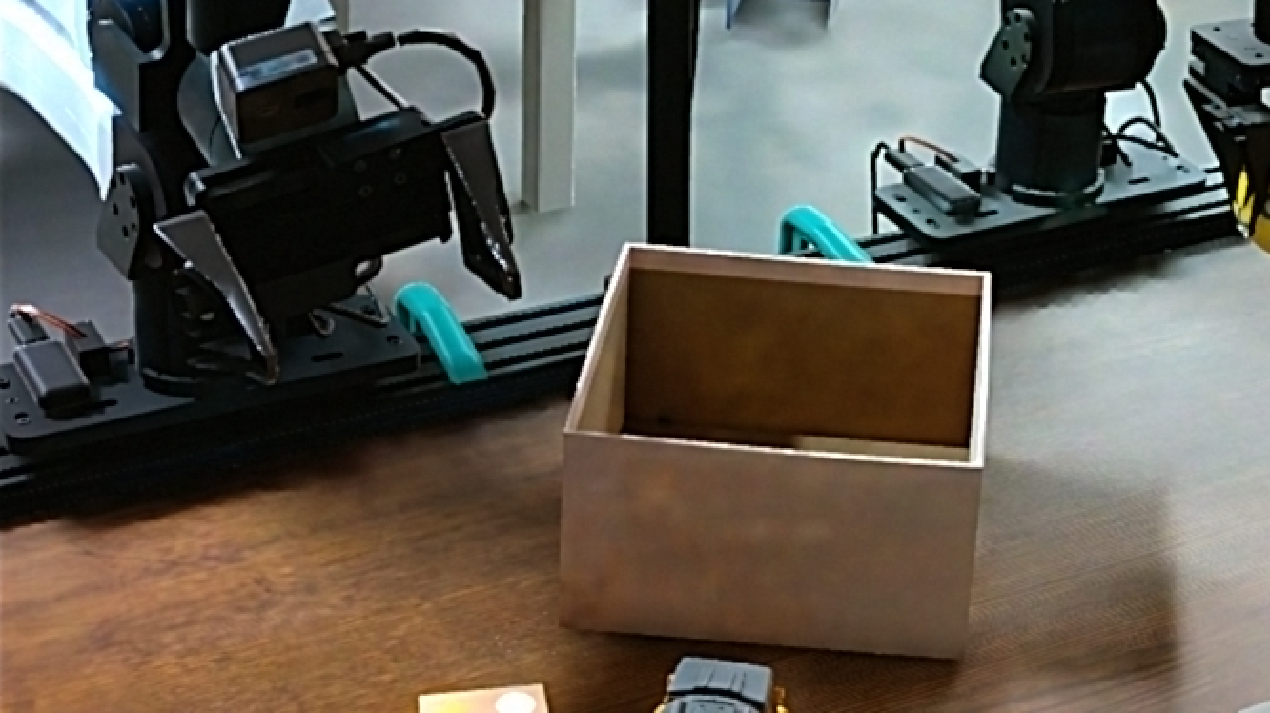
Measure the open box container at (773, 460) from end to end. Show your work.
Actual span ≈ 18.3 cm
Edge pixels: (562, 433), (983, 467)
Span in the image = sqrt((983 - 562)^2 + (467 - 433)^2) = 422 px
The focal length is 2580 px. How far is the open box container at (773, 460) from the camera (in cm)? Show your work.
Depth = focal length * actual span / span in the image = 2580 * 18.3 / 422 = 111.9 cm
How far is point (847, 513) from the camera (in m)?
1.134
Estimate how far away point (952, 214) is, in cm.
146.1
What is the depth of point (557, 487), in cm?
126.9
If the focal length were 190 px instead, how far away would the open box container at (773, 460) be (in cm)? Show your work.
Depth = focal length * actual span / span in the image = 190 * 18.3 / 422 = 8.2 cm
